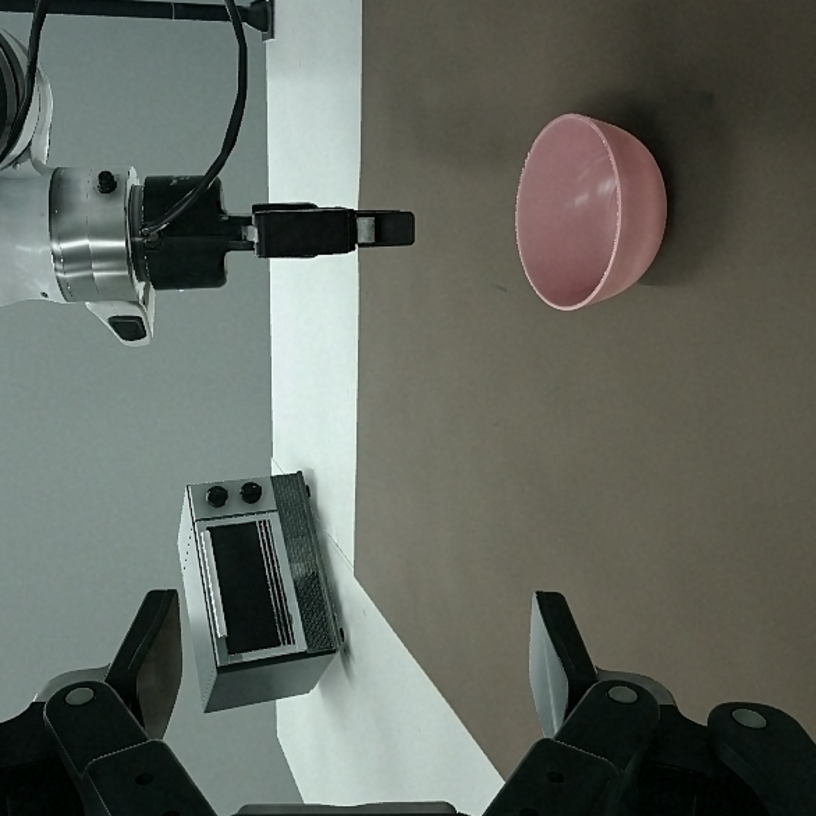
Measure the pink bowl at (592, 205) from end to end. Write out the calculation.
Actual size: about 10.7 cm
Opposite edges: (591, 118), (591, 303)
Size in pixels = 303 - 118 = 185 px
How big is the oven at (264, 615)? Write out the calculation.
Actual size: about 34.8 cm
Opposite edges: (244, 479), (277, 698)
Size in pixels = sqrt((277 - 244)^2 + (698 - 479)^2) = 221 px
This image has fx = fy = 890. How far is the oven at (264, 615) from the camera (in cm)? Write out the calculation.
Distance from the camera = focal length * actual size / size in pixels = 890 * 34.8 / 221 = 140.1 cm
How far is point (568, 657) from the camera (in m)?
0.16
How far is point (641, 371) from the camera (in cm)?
58.6
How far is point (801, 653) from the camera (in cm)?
47.6
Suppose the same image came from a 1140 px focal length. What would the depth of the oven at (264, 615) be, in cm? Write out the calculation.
Distance from the camera = focal length * actual size / size in pixels = 1140 * 34.8 / 221 = 179.5 cm
